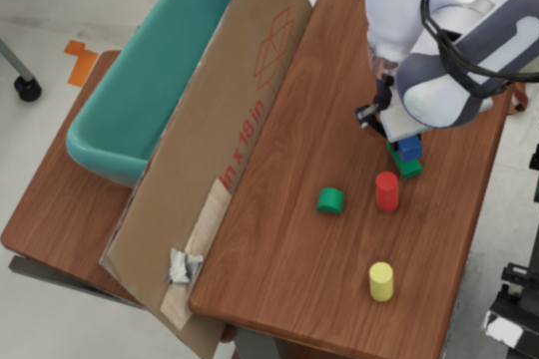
### Teleop here, how wide is the green half round block at x=328, y=204 so I can set the jaws (metres)?
0.04 m

### Give the depth of the green half round block at x=328, y=204 relative to the camera. Give it in metres.
1.33 m

